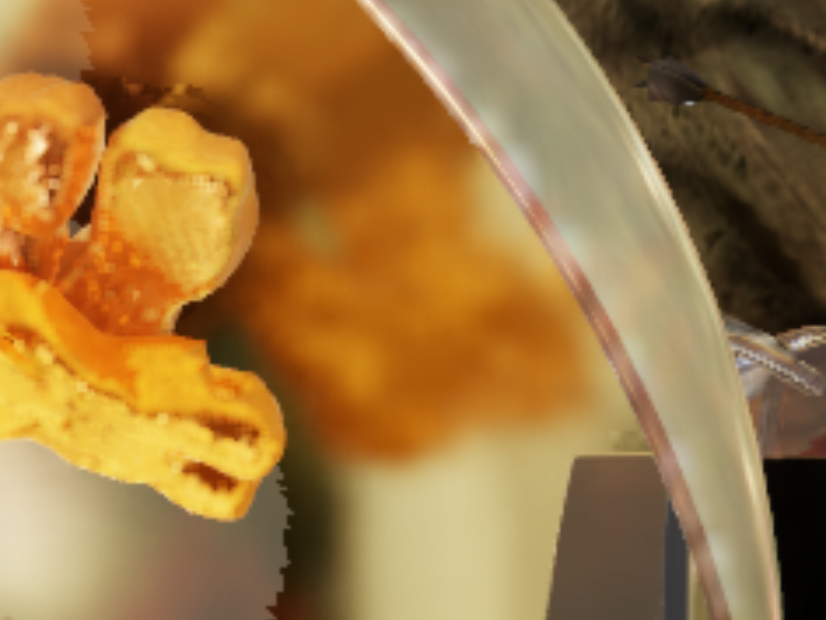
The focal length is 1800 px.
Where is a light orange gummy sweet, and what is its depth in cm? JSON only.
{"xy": [159, 183], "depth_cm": 13.3}
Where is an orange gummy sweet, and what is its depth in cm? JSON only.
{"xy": [33, 355], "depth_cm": 13.0}
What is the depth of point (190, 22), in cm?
13.6
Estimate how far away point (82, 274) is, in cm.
13.7
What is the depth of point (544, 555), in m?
0.13
